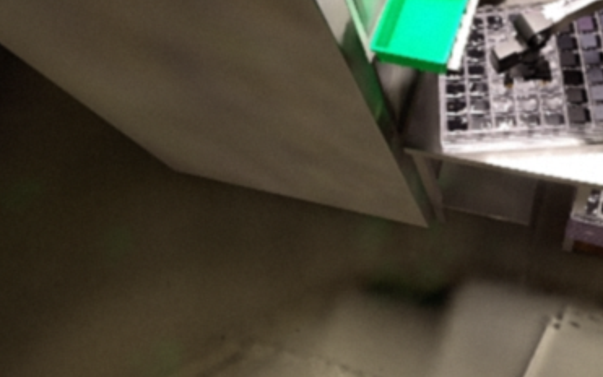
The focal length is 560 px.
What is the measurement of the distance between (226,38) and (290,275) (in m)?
1.360

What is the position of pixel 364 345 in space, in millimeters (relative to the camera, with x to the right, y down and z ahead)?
(255, 614, 2254)

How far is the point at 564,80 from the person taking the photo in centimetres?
140.9

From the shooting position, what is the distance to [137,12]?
136.3 centimetres

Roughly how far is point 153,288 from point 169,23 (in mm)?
1589

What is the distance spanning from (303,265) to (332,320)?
271 mm

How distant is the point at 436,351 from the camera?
2.149 metres

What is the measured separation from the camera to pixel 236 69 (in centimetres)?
146.2

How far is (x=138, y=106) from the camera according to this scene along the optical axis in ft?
6.710

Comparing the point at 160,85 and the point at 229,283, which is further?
the point at 229,283

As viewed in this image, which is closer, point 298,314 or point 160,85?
point 160,85

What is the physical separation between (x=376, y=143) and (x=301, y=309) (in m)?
1.034

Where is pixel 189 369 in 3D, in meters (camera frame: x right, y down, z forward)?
(-0.445, 0.735, 2.473)

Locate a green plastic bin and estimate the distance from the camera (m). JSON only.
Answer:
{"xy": [423, 30], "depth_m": 1.248}

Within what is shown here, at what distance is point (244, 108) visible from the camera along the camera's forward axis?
1702mm

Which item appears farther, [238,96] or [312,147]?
[312,147]

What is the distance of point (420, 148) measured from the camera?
63.08 inches

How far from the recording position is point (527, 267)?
7.001 feet
